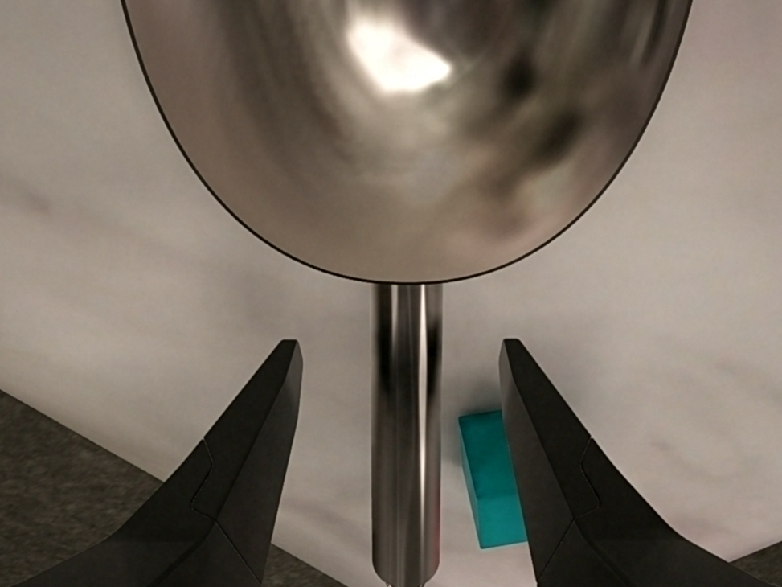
Right now, the surface at 7,324 is 14.3 cm from the gripper tips.
From the fingertips, the distance to the surface at 498,112 comes to 6.8 cm.
Depth-wise, along the approach, the surface at 2,299 lies in front of the fingers by 3.4 cm.
